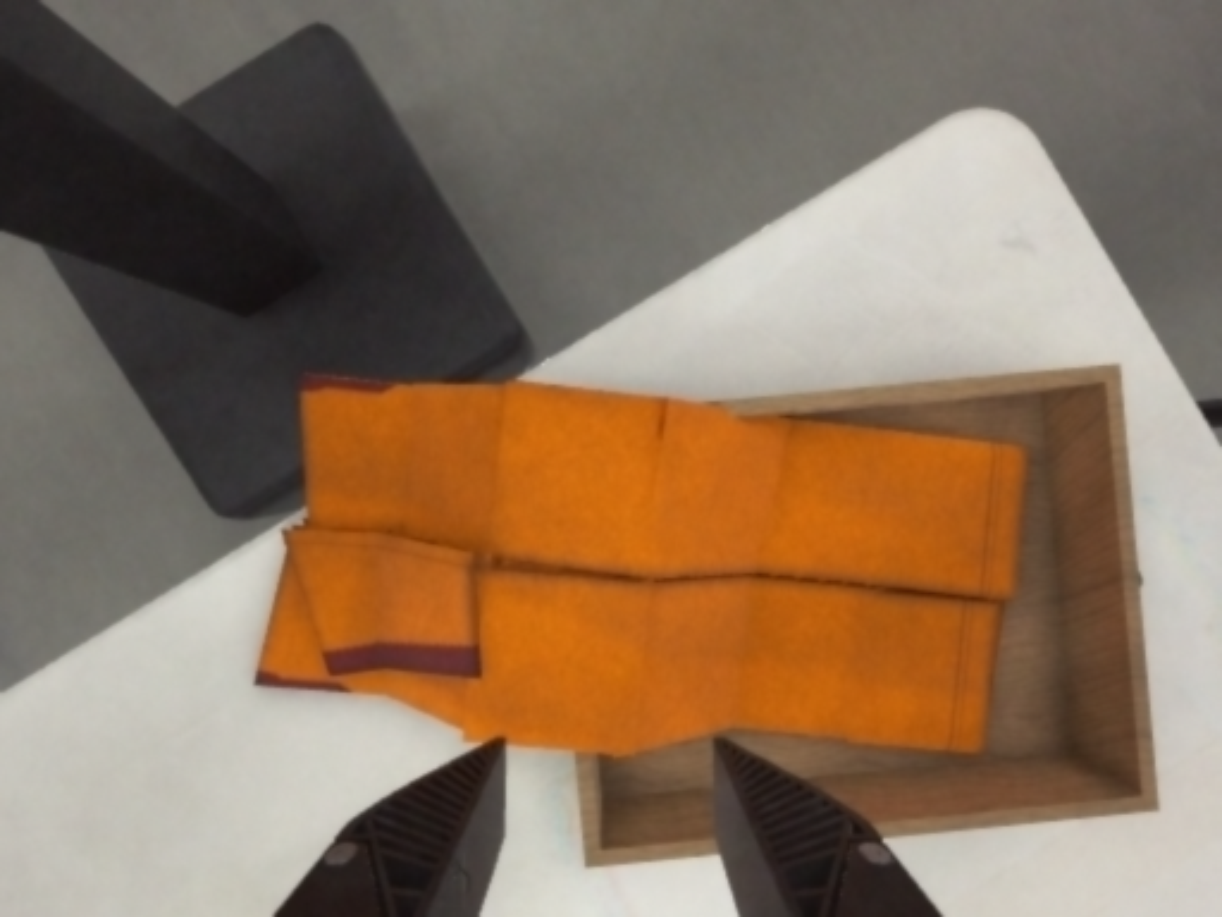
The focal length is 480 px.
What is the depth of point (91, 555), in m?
1.015
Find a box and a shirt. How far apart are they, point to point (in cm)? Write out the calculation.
Box: pixel (1053, 662), depth ≈ 26.6 cm
Shirt: pixel (881, 540), depth ≈ 25.4 cm
Difference in the image plane ≈ 12.2 cm
Depth difference = 26.6 − 25.4 = 1.2 cm
Straight-line distance = √(difference in the image plane² + depth difference²) = √(12.2² + 1.2²) = 12.3 cm
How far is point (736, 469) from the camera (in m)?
0.234
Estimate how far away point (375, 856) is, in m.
0.088
